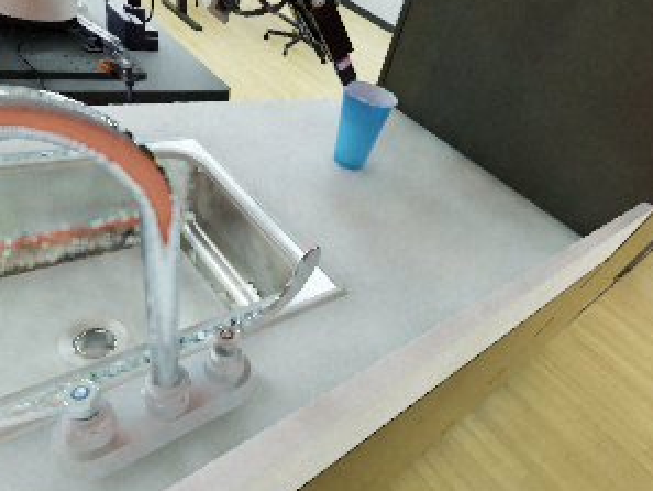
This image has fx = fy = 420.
(1) Which lies at the greater depth: the blue cup near (359, 139) or the surface at (440, 348)?
Solution: My answer is the blue cup near (359, 139).
(2) How far is the surface at (86, 69) located from the surface at (449, 441)? In cm, please.
Solution: roughly 137.6 cm
(3) Checking: how far is the surface at (546, 51) from my camera right now? In cm, please.
Solution: Looks like 76.7 cm.
(4) distance the surface at (627, 58) and the blue cup near (359, 139)
In cm, please.
Solution: I get 42.7 cm.
(5) Is the surface at (144, 124) further back in the scene than the surface at (478, 183)? True or false?
Solution: false
(6) depth from camera for the surface at (86, 69)
In cm, please.
Solution: Estimated at 75.9 cm.
(7) Between the surface at (627, 58) and the surface at (449, 441), which is nearer the lens?
Solution: The nearer one is the surface at (627, 58).
(8) Give the 3D distance separating the surface at (144, 124) and the surface at (546, 51). In cm, please.
Solution: Estimated: 67.5 cm.
